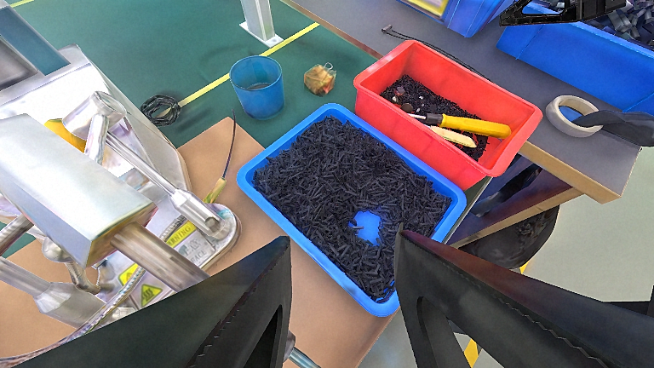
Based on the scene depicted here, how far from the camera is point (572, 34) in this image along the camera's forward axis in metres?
0.35

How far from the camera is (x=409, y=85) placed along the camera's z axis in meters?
0.37

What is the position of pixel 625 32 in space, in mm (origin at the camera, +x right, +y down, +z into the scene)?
(412, -209, 334)

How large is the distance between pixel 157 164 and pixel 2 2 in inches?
5.97

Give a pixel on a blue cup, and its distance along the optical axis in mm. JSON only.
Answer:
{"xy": [248, 73], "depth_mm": 342}

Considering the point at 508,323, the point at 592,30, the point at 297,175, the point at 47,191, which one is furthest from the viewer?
the point at 592,30

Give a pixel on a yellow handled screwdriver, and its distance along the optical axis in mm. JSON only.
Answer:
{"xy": [453, 122], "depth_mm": 320}

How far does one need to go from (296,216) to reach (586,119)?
0.43 metres

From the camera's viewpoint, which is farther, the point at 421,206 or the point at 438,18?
the point at 438,18

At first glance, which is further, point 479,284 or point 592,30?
point 592,30

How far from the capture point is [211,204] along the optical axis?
0.27 m

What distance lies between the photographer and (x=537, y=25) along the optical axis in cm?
37.4

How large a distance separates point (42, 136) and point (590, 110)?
574 millimetres

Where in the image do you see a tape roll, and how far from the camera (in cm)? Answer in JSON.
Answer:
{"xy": [566, 126], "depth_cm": 33.9}

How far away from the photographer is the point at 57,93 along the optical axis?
8.38 inches

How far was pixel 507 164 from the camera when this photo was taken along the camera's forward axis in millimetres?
252

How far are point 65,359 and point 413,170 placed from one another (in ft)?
1.00

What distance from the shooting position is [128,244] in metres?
0.10

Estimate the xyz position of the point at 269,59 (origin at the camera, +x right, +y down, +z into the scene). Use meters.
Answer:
(-0.078, -0.168, 0.327)

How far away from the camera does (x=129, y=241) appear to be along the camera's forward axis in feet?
0.34
